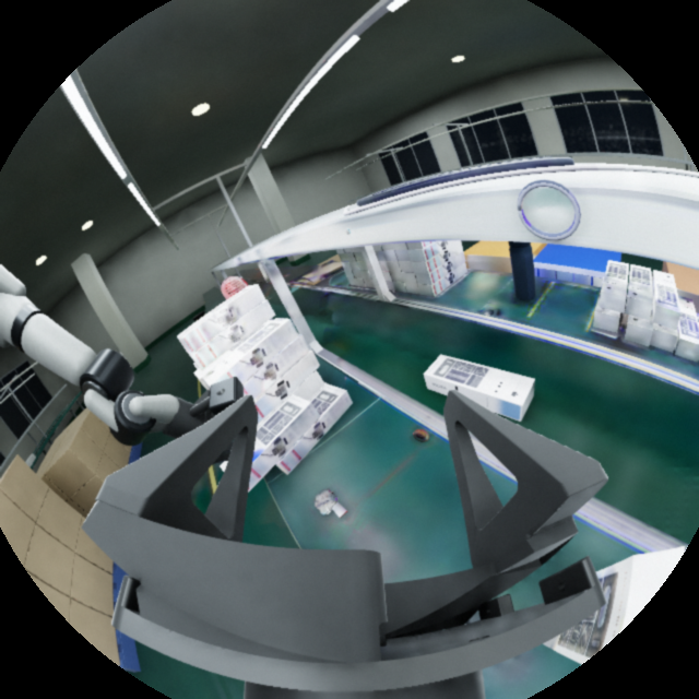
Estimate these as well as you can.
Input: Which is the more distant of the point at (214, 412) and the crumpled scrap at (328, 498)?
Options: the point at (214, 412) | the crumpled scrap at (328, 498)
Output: the crumpled scrap at (328, 498)
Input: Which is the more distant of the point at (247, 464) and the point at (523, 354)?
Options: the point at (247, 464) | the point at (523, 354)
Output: the point at (523, 354)
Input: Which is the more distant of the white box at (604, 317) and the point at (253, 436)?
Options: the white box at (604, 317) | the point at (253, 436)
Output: the white box at (604, 317)
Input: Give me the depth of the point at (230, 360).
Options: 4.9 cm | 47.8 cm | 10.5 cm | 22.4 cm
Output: 47.8 cm
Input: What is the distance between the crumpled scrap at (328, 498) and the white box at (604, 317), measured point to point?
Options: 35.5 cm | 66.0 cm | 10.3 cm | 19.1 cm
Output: 66.0 cm
